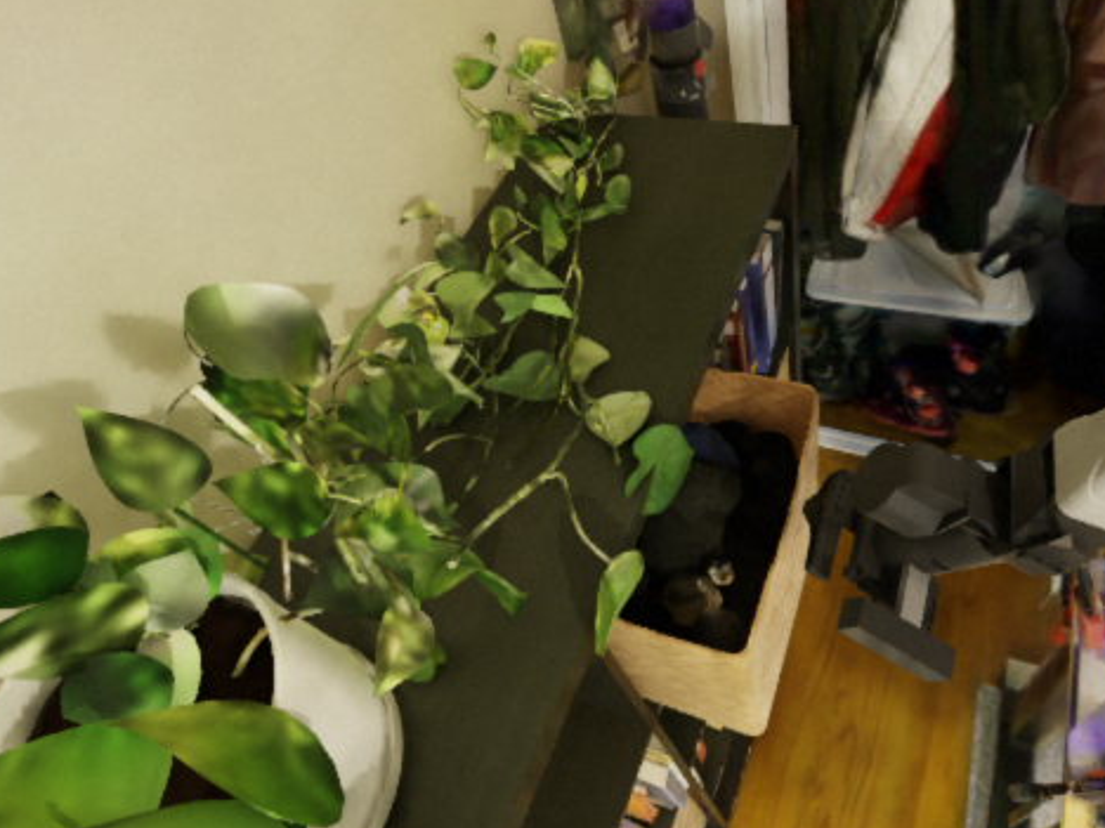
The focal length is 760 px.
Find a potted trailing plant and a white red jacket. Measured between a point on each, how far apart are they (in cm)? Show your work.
Potted trailing plant: at (197, 779), depth: about 49.2 cm
White red jacket: at (898, 178), depth: about 158.4 cm
Offset across the image: about 110.9 cm
Depth offset = 158.4 - 49.2 = 109.2 cm
Straight-line distance = sqrt(offset across the image^2 + depth offset^2) = sqrt(110.9^2 + 109.2^2) = 155.6 cm
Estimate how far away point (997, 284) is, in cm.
218.9
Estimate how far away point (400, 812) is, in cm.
62.4
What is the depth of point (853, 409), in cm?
244.4
